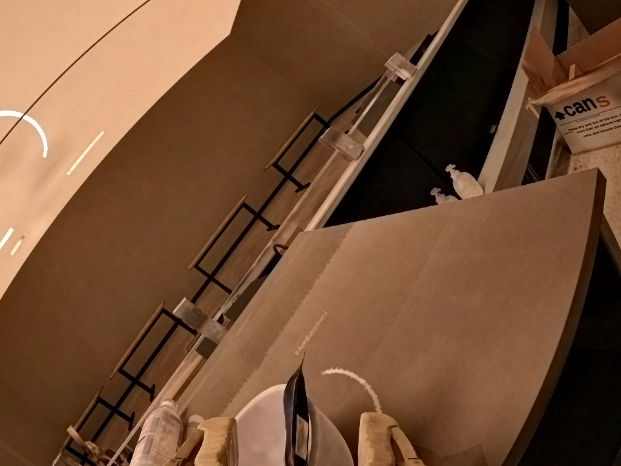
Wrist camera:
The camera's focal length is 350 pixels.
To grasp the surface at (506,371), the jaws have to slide right.
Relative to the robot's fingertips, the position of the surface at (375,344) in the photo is higher.
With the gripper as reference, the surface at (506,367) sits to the right.
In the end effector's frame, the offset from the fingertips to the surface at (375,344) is 2.6 inches to the right, 0.6 inches down and 6.4 inches forward.
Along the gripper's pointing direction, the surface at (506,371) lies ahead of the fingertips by 1.3 inches.
